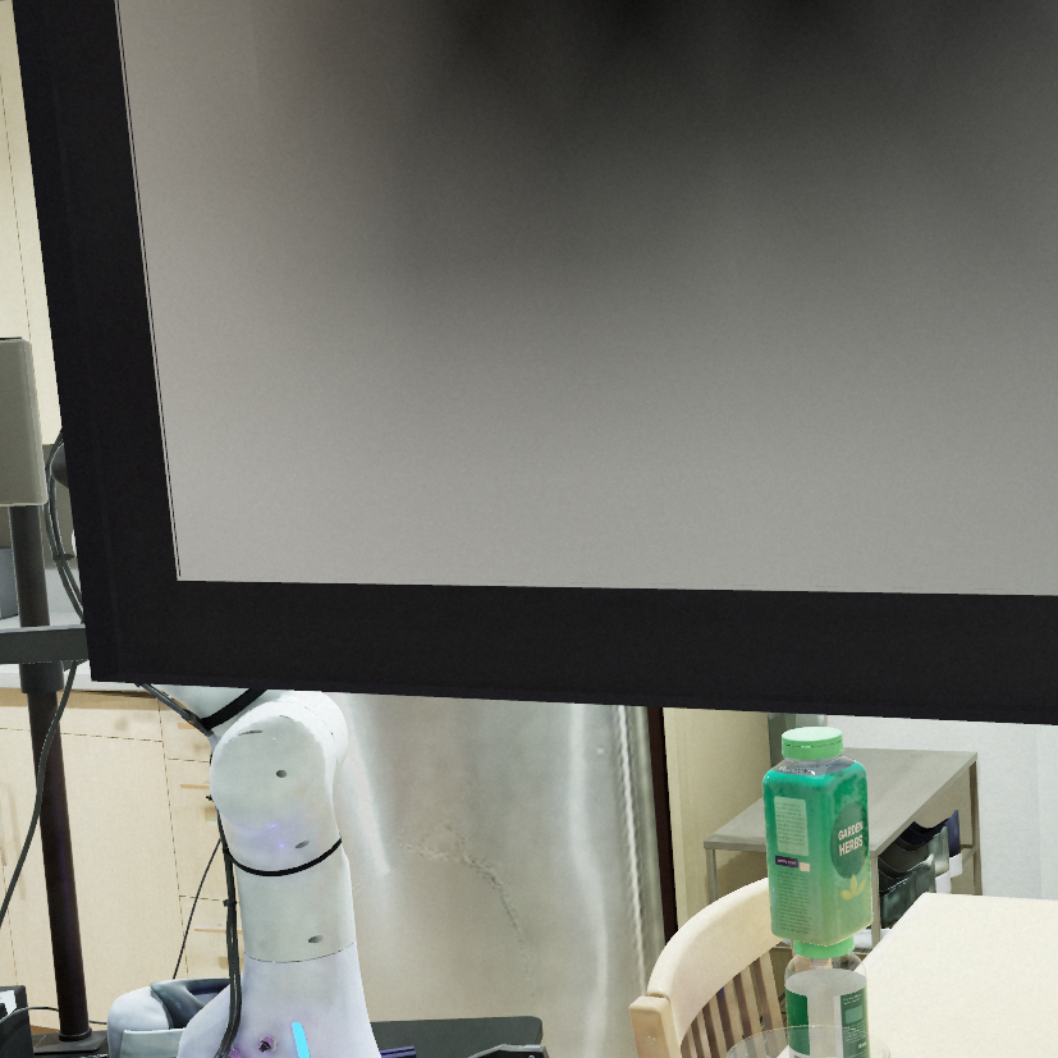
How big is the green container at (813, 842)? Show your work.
True size: about 17.5 cm
Edge pixels: (813, 760), (821, 945)
Apparent size = sqrt((821 - 813)^2 + (945 - 760)^2) = 185 px
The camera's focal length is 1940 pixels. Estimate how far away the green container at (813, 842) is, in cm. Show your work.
Depth = focal length * true size / apparent size = 1940 * 17.5 / 185 = 183.5 cm
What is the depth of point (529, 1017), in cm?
224.4
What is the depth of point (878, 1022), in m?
2.06
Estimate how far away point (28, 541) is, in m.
2.16
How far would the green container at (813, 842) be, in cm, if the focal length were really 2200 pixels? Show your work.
Depth = focal length * true size / apparent size = 2200 * 17.5 / 185 = 208.1 cm
